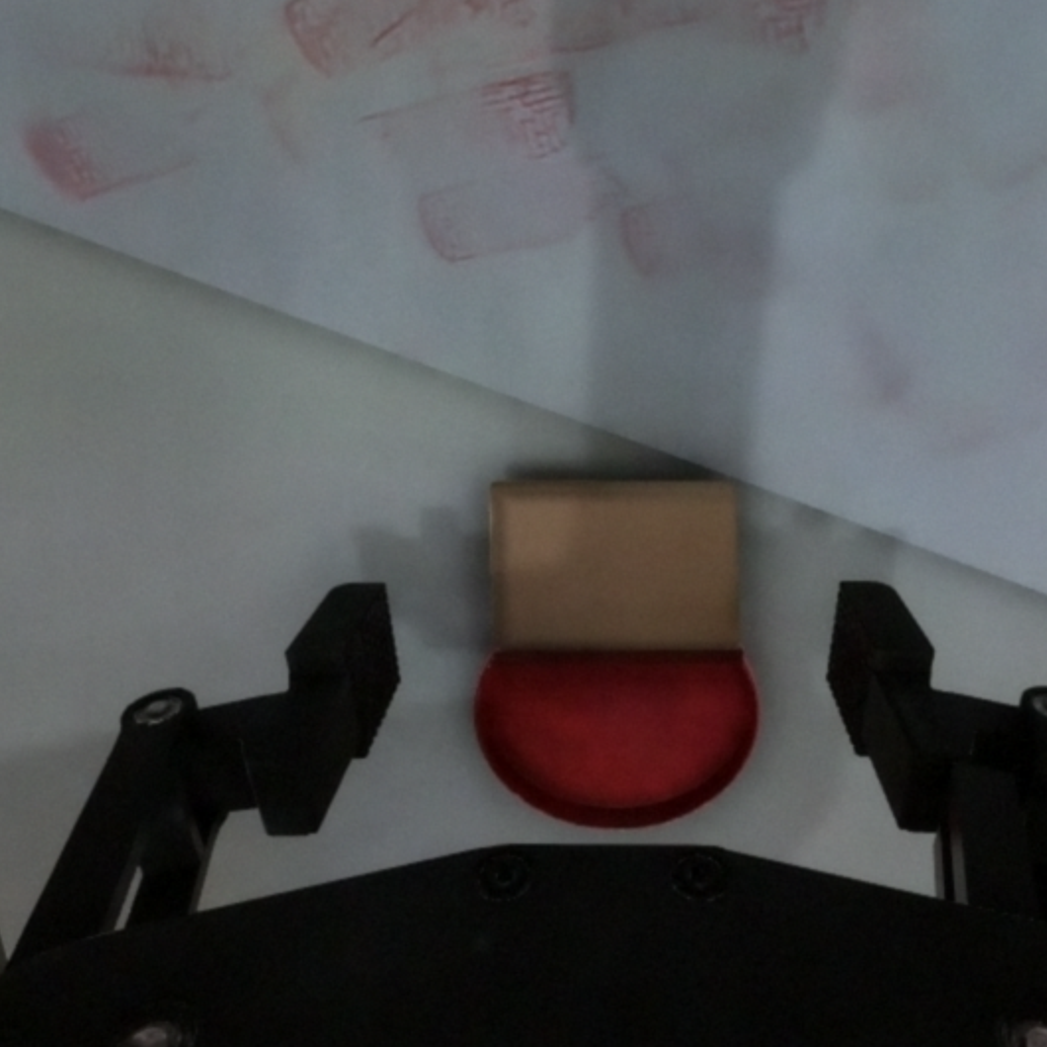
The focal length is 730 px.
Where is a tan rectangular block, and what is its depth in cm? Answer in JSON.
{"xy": [629, 593], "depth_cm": 13.1}
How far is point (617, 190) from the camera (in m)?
0.127
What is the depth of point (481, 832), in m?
0.188
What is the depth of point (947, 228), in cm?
12.9
